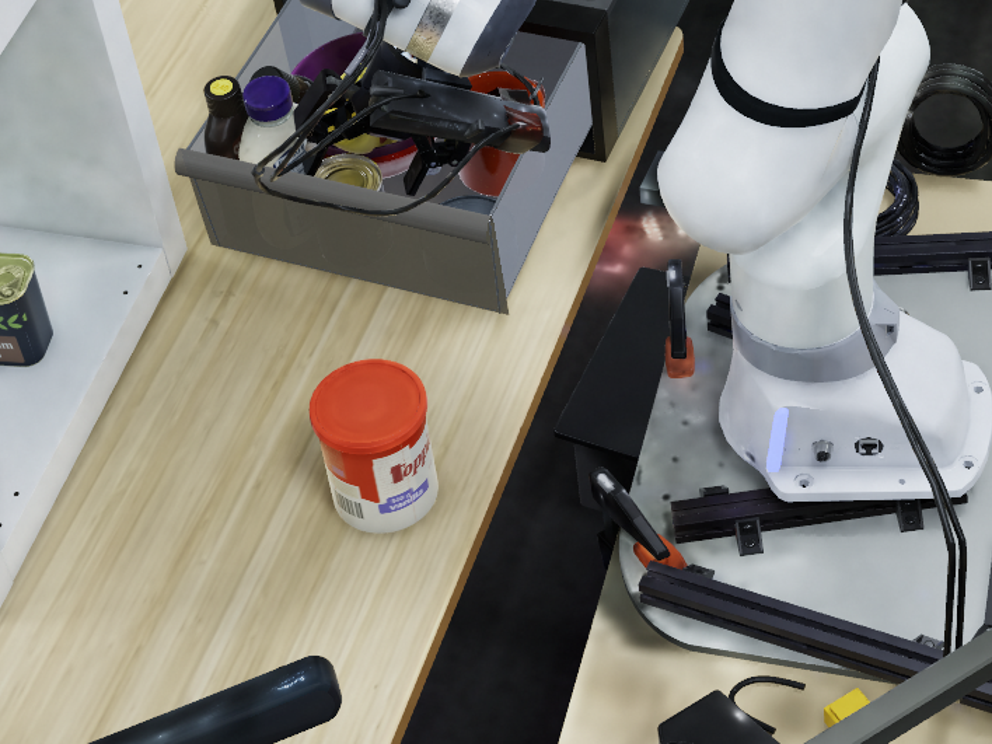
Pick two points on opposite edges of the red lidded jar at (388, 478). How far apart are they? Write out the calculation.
Actual size: about 8.3 cm
Edge pixels: (332, 491), (435, 468)
Size in the image = sqrt((435 - 332)^2 + (491 - 468)^2) = 106 px
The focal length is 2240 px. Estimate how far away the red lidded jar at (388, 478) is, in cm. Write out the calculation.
Distance from the camera = focal length * actual size / size in the image = 2240 * 8.3 / 106 = 175.4 cm
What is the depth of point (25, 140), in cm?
190.0
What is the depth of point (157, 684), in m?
1.678
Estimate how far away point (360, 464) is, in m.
1.706
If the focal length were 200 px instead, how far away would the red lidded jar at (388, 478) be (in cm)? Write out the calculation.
Distance from the camera = focal length * actual size / size in the image = 200 * 8.3 / 106 = 15.7 cm
